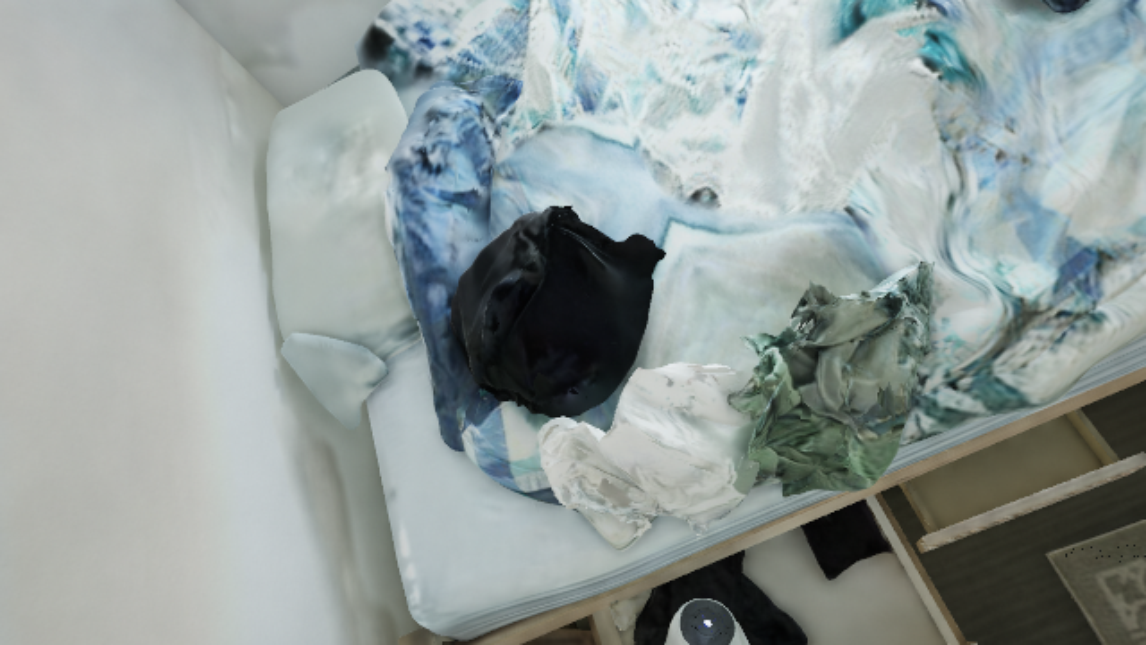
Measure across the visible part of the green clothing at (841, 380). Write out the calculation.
Physical size ≈ 21.0 cm
Edge pixels: (743, 388), (920, 374)
Apparent size = √((920 − 743)² + (388 − 374)²) = 178 px
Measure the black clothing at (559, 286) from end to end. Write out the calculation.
Physical size ≈ 29.0 cm
Edge pixels: (515, 401), (585, 222)
Apparent size = √((585 − 515)² + (401 − 222)²) = 192 px
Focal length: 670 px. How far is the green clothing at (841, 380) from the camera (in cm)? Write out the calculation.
Depth = focal length × physical size / apparent size = 670 × 21.0 / 178 = 79.0 cm
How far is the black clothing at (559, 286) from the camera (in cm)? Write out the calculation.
Depth = focal length × physical size / apparent size = 670 × 29.0 / 192 = 101.2 cm
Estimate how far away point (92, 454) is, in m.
0.755
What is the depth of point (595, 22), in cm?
130.9
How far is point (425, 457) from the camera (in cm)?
108.6
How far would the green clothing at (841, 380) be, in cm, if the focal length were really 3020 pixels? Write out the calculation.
Depth = focal length × physical size / apparent size = 3020 × 21.0 / 178 = 356.3 cm
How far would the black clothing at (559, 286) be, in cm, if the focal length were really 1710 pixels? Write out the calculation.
Depth = focal length × physical size / apparent size = 1710 × 29.0 / 192 = 258.3 cm
